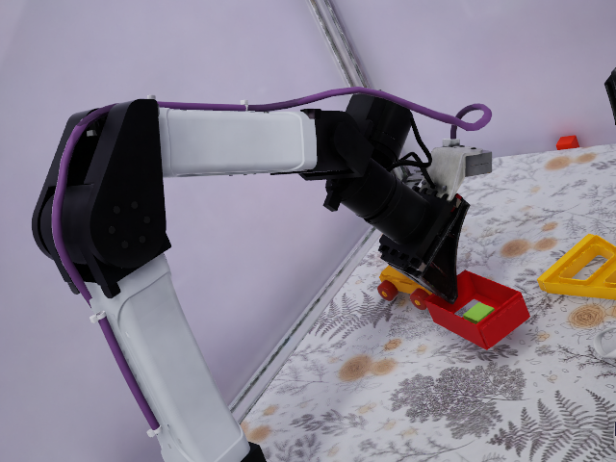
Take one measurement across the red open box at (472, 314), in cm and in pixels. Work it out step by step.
Real size ~ 7.2 cm
Edges: (461, 336), (491, 280)
Apparent size = sqrt((491 - 461)**2 + (336 - 280)**2) = 64 px
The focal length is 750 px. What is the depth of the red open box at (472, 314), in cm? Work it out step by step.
Distance = focal length * real size / apparent size = 750 * 7.2 / 64 = 84.4 cm
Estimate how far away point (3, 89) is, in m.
0.849
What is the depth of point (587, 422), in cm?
70.7
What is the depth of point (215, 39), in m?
1.080
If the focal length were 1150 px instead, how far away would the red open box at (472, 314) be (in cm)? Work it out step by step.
Distance = focal length * real size / apparent size = 1150 * 7.2 / 64 = 129.4 cm
